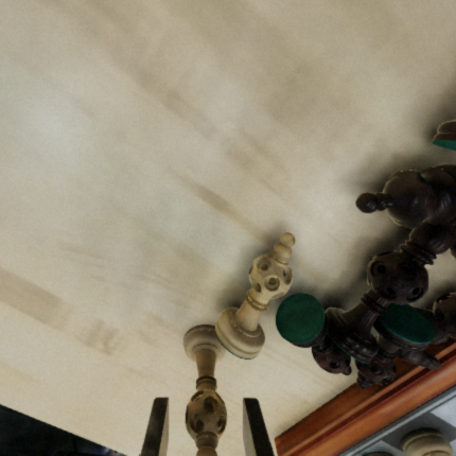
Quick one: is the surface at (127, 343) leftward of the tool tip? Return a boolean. true
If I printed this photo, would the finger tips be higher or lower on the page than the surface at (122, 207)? In the photo, the finger tips appear lower than the surface at (122, 207).
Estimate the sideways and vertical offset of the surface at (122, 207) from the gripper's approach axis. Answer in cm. Move 4.4 cm to the left and 10.0 cm up.
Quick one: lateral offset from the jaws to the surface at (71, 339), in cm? About 9.0 cm to the left.
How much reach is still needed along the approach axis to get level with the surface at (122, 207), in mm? Close to 13 mm.
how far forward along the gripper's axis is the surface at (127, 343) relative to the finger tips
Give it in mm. The surface at (127, 343): 45 mm.
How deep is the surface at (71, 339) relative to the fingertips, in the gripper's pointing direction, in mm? That'd be 45 mm.
